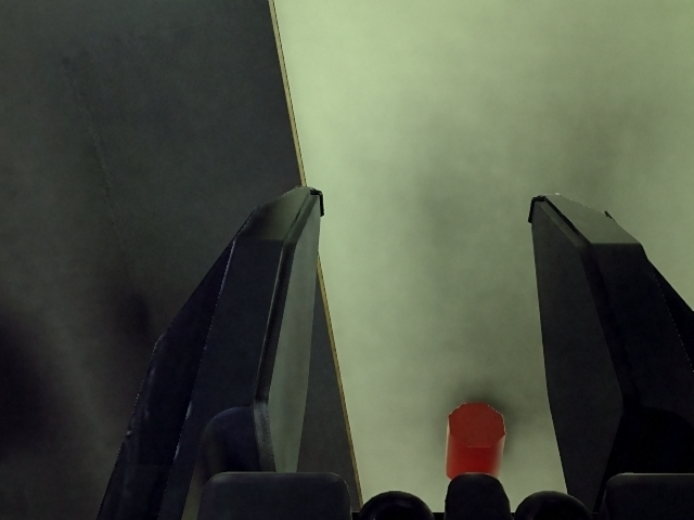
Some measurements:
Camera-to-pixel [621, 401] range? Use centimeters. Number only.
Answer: 7.7
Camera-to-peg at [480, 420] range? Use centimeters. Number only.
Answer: 21.4
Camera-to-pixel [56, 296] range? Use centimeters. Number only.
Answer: 112.3
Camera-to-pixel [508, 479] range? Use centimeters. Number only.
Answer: 23.8
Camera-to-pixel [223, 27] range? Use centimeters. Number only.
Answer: 93.9
